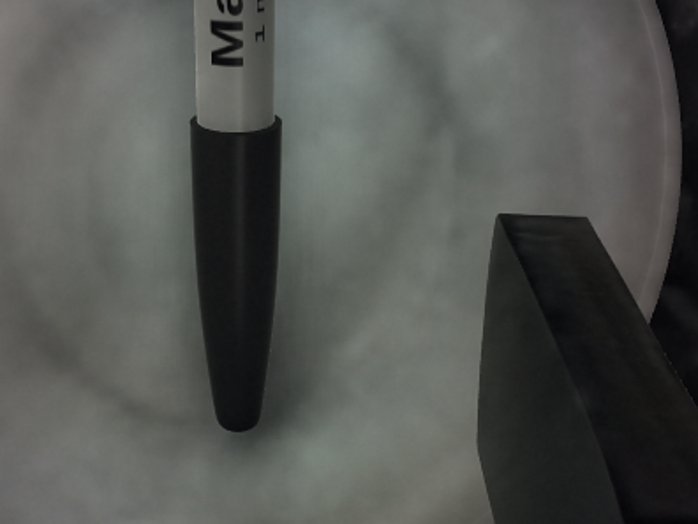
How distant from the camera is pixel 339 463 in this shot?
18.2 centimetres

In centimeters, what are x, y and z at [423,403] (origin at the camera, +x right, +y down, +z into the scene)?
(1.1, 2.1, 18.5)

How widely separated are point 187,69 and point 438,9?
42 millimetres

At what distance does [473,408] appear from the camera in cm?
17.7

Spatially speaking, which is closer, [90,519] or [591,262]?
[591,262]

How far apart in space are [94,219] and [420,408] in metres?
0.061

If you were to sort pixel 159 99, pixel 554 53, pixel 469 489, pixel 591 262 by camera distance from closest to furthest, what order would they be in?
1. pixel 591 262
2. pixel 469 489
3. pixel 554 53
4. pixel 159 99

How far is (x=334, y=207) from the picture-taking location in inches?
7.88

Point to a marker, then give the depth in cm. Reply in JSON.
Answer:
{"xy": [226, 59], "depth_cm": 16.2}

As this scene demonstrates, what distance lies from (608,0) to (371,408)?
71 millimetres

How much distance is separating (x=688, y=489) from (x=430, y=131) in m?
0.142

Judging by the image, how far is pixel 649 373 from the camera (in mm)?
71

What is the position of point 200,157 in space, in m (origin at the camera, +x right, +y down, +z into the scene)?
(-0.021, -0.014, 0.168)

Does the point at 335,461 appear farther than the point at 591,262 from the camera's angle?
Yes

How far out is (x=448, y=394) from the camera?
183mm

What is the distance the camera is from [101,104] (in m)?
0.199

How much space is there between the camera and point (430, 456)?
0.174 m

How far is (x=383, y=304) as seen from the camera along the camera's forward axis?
0.199 meters
